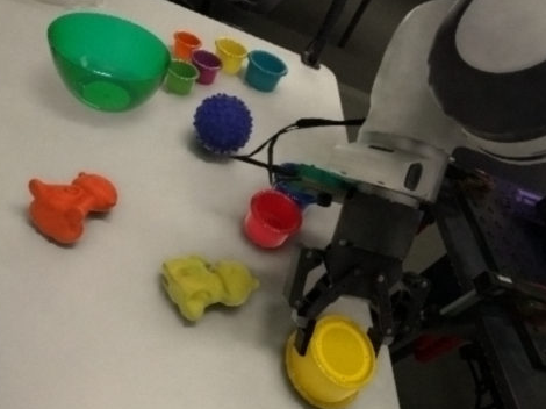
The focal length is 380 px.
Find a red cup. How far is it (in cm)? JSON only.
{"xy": [271, 205], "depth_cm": 50.7}
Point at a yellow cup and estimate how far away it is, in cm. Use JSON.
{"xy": [338, 339], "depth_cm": 37.4}
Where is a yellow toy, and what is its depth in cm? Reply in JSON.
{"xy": [182, 274], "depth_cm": 38.6}
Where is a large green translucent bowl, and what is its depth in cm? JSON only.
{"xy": [123, 63], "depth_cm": 57.7}
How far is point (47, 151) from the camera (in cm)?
45.3
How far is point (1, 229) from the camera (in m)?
0.374
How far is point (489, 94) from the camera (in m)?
0.221
